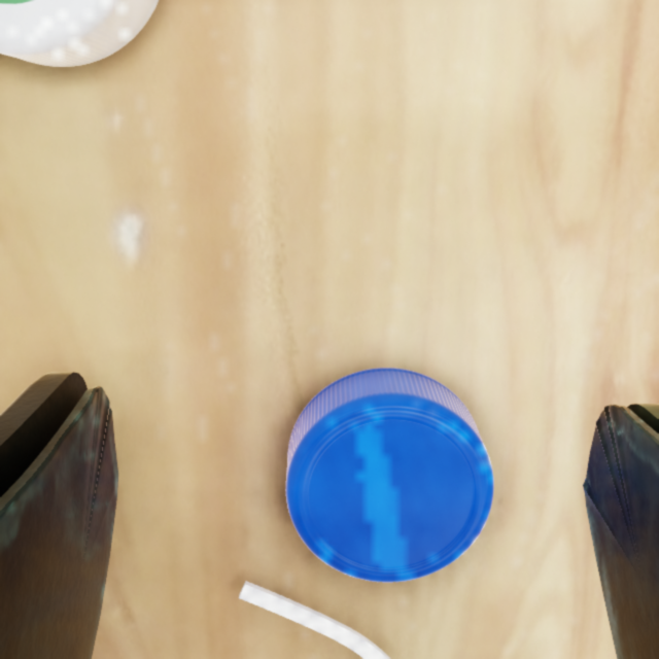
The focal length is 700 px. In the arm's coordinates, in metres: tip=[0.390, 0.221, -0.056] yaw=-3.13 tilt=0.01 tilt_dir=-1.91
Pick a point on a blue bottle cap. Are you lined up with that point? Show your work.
Blue bottle cap: pixel (350, 466)
Where the gripper would land: (347, 459)
Gap right in the picture ≈ 0.001 m
Gap up in the picture ≈ -0.001 m
Picture right, in the arm's axes = (cos(yaw), sin(yaw)) = (cos(-3.13), sin(-3.13)) = (-1.000, -0.012)
Picture up, in the arm's axes = (-sin(yaw), cos(yaw)) = (0.012, -1.000)
Move = gap right · picture right + gap up · picture up = 0.001 · (-1.000, -0.012) + (-0.001) · (0.012, -1.000) = (-0.001, 0.001) m
Target = tip + move = (0.390, 0.221) + (-0.001, 0.001) = (0.389, 0.222) m
Length of the move = √((-0.001)² + 0.001²) = 0.001 m
Lined up (within 0.02 m)? 0.001 < 0.02, so yes
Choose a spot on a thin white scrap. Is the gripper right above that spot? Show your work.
Thin white scrap: pixel (284, 607)
Where the gripper would land: (347, 459)
Gap right in the picture ≈ -0.009 m
Gap up in the picture ≈ -0.032 m
Picture right, in the arm's axes = (cos(yaw), sin(yaw)) = (cos(-3.13), sin(-3.13)) = (-1.000, -0.012)
Picture up, in the arm's axes = (-sin(yaw), cos(yaw)) = (0.012, -1.000)
Move = gap right · picture right + gap up · picture up = -0.009 · (-1.000, -0.012) + (-0.032) · (0.012, -1.000) = (0.009, 0.032) m
Target = tip + move = (0.390, 0.221) + (0.009, 0.032) = (0.399, 0.253) m
Length of the move = √(0.009² + 0.032²) = 0.033 m
Lined up (within 0.02 m)? 0.033 ≥ 0.02, so no
